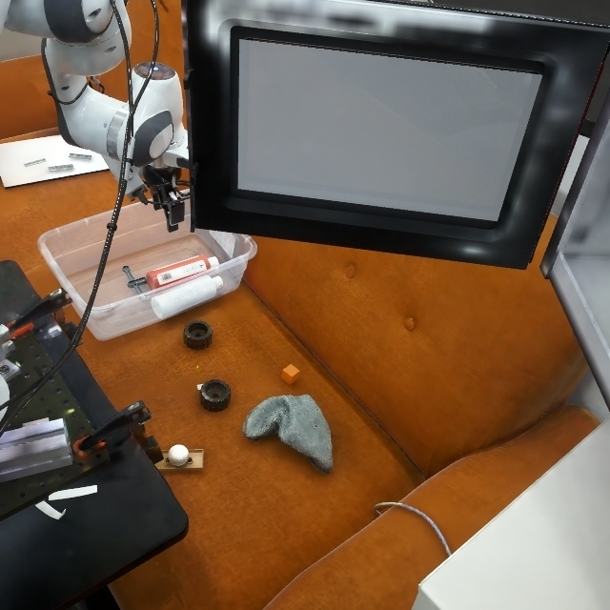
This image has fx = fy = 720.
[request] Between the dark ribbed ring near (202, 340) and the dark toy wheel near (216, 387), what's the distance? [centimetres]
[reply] 12
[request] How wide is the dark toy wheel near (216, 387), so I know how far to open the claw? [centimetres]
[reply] 6
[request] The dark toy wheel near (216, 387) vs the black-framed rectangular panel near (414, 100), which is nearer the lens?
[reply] black-framed rectangular panel
